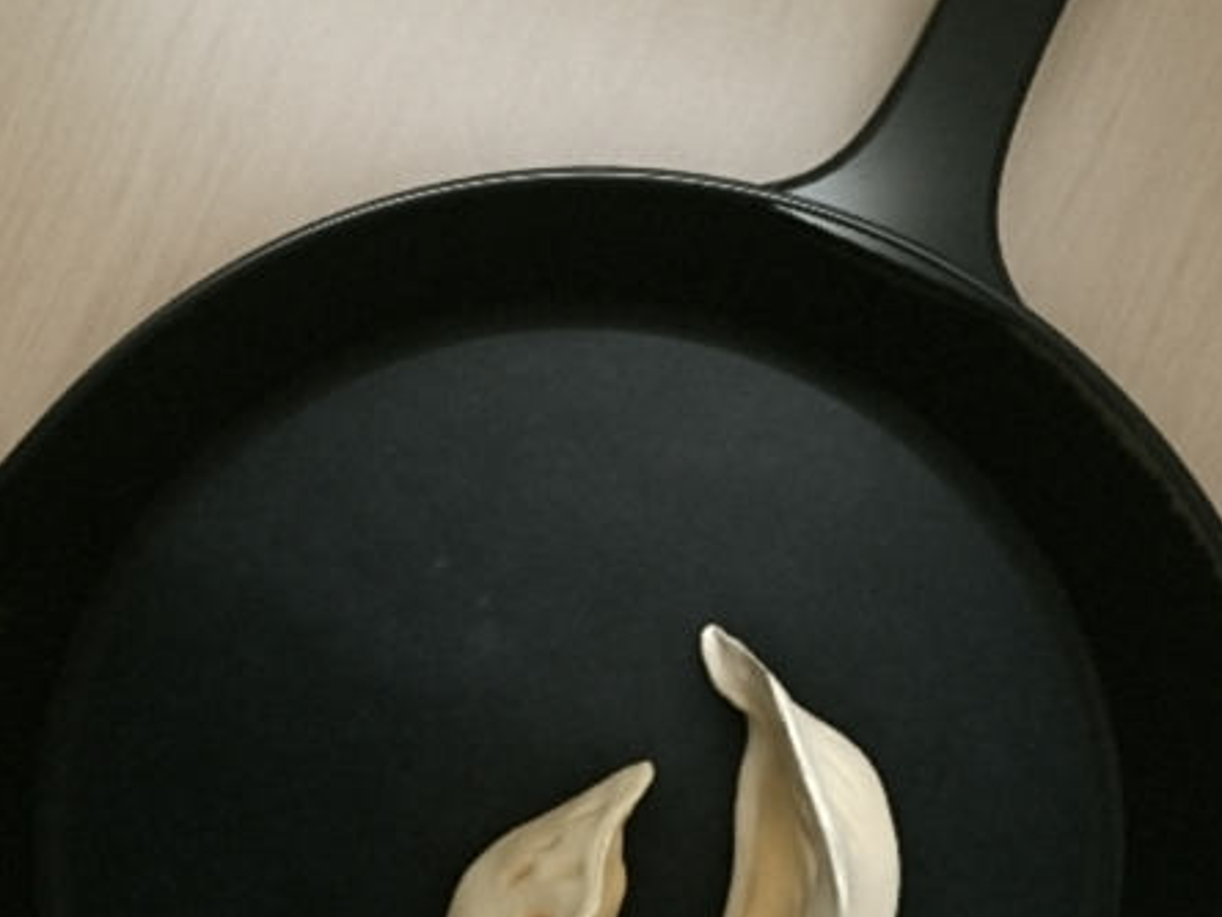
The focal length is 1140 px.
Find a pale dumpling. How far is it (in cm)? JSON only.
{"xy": [802, 846], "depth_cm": 17.6}
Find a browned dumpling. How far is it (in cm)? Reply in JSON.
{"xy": [557, 888], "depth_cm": 17.6}
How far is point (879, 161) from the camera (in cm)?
16.4
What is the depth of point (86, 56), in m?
0.20
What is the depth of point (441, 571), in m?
0.20
